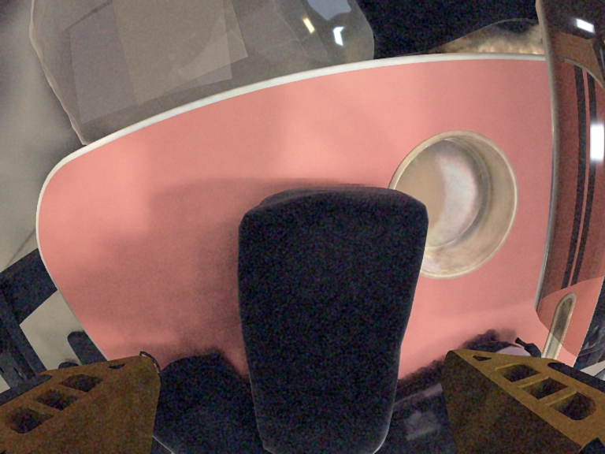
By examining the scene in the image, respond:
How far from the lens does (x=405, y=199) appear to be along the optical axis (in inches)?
3.73

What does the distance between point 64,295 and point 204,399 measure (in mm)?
123

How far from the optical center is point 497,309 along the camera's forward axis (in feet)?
0.514

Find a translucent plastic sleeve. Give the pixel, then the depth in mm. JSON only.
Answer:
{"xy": [105, 87], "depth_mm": 270}

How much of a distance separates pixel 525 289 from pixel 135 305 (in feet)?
0.781

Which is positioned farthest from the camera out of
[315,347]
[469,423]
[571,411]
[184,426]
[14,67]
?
[14,67]

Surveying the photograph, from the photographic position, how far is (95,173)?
130mm

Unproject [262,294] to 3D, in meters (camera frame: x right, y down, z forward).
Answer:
(-0.012, 0.020, 0.089)

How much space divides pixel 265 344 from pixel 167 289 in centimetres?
8.3

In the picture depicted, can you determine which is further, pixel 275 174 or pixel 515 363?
pixel 275 174

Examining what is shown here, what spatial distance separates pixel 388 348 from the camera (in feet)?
0.322

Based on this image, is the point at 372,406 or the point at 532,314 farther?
the point at 532,314

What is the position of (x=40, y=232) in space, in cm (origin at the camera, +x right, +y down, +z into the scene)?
(-16.5, 0.4, 14.2)

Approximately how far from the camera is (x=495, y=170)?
140 millimetres

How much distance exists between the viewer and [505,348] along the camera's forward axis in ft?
0.468

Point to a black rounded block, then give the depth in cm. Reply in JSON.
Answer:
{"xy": [324, 388], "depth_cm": 10.1}

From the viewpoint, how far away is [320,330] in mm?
91

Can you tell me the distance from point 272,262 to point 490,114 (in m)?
0.120

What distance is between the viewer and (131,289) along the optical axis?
0.504ft
